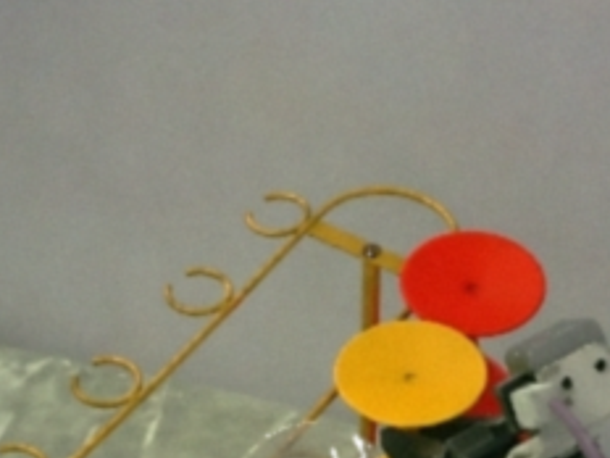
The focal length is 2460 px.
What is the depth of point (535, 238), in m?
1.51
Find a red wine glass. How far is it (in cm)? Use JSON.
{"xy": [458, 290], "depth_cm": 127.1}
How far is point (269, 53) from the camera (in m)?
1.47
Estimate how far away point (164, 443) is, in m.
1.65
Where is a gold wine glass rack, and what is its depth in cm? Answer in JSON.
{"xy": [374, 261], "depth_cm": 128.6}
